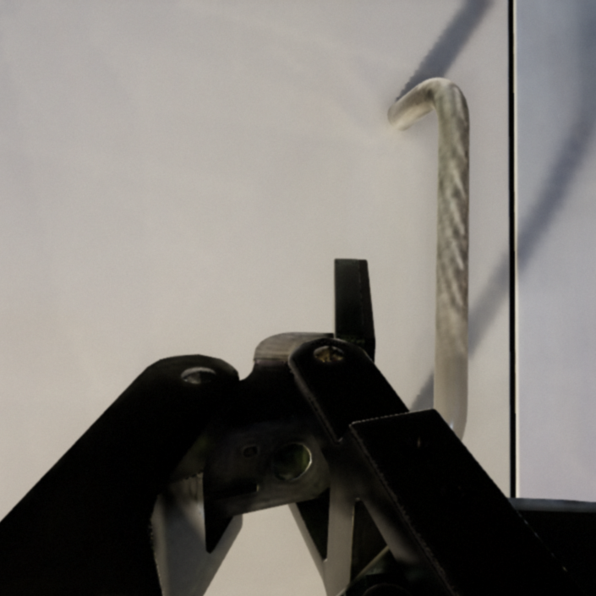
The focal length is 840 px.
Does the spot at (41,175) lie closer than 5 cm to the tips of the claw?
Answer: No
Tell me the distance from the viewpoint to the spot at (437,18). (in cm)
Answer: 25.7 cm
